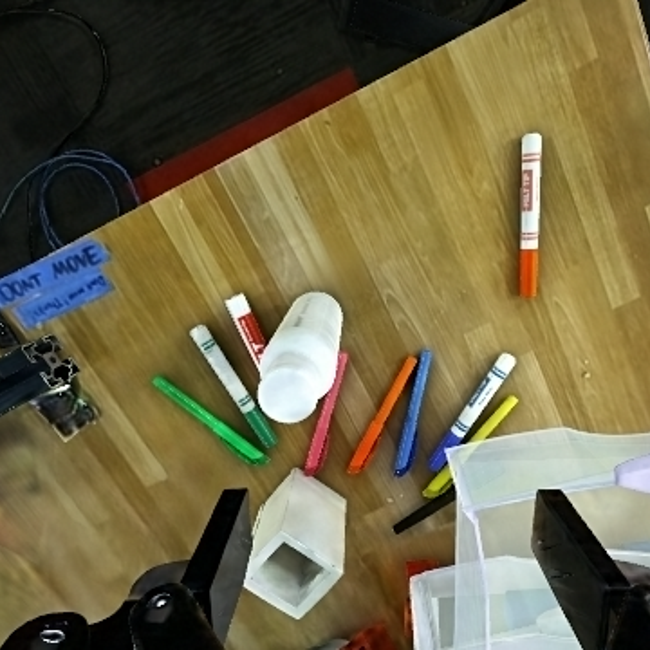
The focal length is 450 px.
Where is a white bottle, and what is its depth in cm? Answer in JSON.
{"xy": [316, 313], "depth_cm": 33.9}
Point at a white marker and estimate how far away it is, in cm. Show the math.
Location: (215, 362)
Opposite edges: (195, 327), (250, 409)
Size in pixels = sqrt((250 - 195)^2 + (409 - 327)^2) = 99 px
True size: about 9.4 cm
Depth = focal length * true size / size in pixels = 450 * 9.4 / 99 = 42.7 cm
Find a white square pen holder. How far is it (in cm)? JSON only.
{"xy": [306, 571], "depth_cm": 43.2}
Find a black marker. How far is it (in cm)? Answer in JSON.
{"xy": [427, 511], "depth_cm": 46.4}
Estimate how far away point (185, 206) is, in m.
0.396
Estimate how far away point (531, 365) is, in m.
0.435
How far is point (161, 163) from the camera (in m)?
1.100
